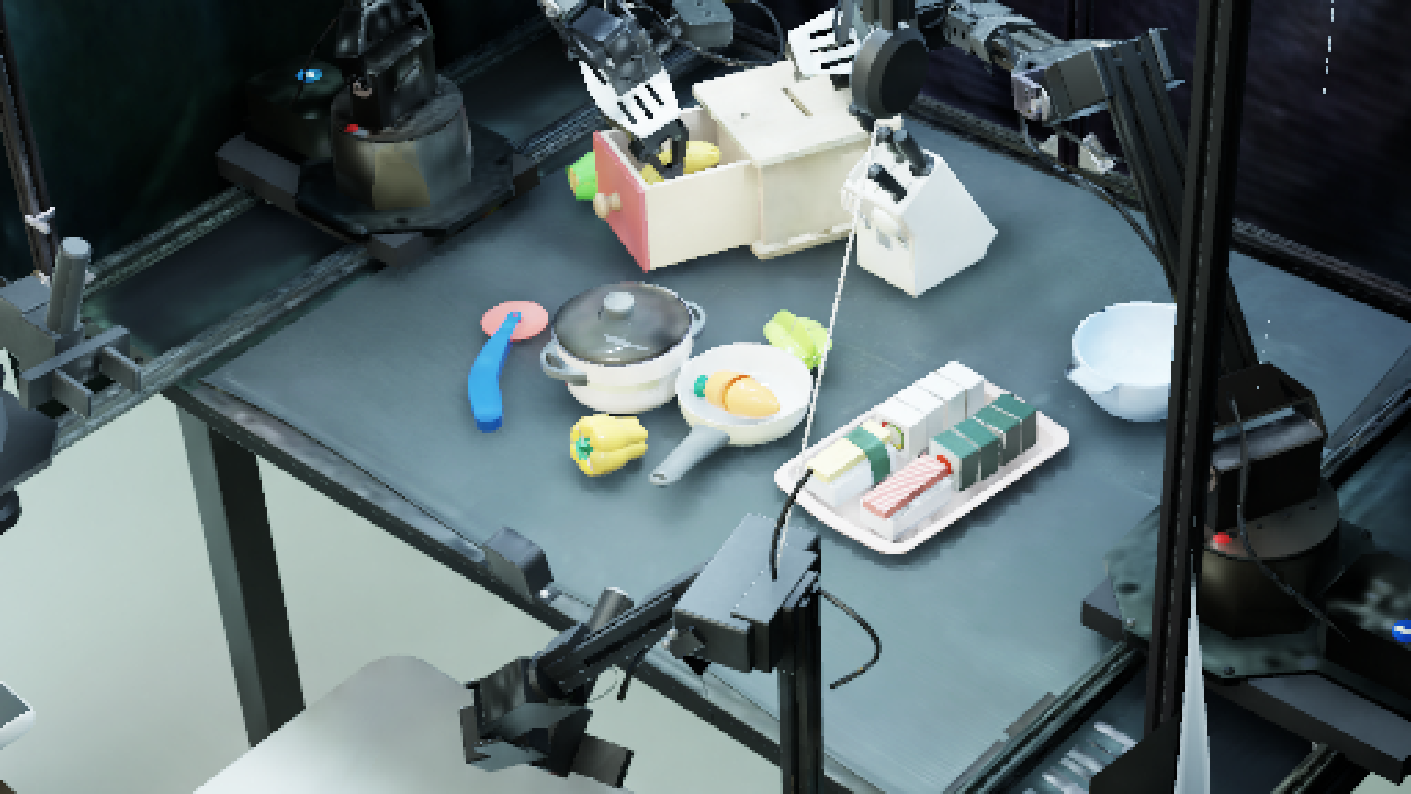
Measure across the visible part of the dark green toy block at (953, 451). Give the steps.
Real size ≈ 4.9 cm
Opposite edges: (939, 432), (975, 481)
Size in pixels = √((975 - 939)² + (481 - 432)²) = 61 px
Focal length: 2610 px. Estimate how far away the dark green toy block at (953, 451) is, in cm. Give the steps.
Distance from the camera = focal length × real size / size in pixels = 2610 × 4.9 / 61 = 209.7 cm
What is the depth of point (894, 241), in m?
2.324
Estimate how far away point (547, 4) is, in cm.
224.4
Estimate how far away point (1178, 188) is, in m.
1.898
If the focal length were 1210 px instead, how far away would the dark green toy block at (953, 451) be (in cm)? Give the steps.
Distance from the camera = focal length × real size / size in pixels = 1210 × 4.9 / 61 = 97.2 cm
